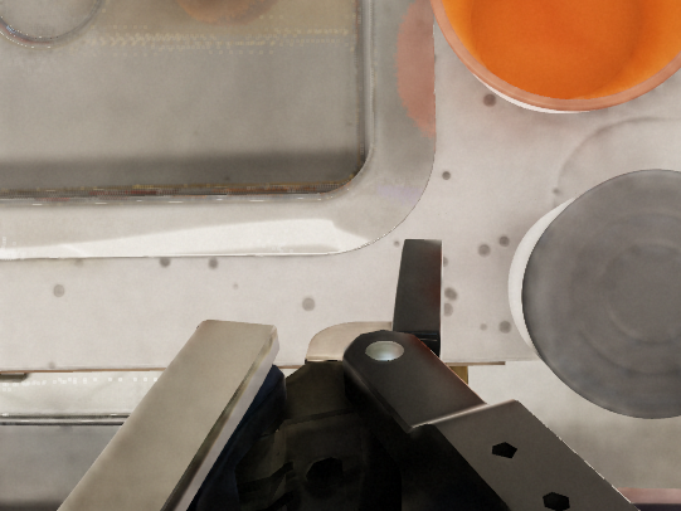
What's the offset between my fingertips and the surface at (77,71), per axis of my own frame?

Left: 6.0 inches, up: 0.0 inches and forward: 5.4 inches.

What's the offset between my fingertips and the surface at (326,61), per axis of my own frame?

Left: 2.8 inches, up: 0.2 inches and forward: 5.4 inches.

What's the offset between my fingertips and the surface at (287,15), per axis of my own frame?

Left: 3.3 inches, up: 0.7 inches and forward: 5.7 inches.

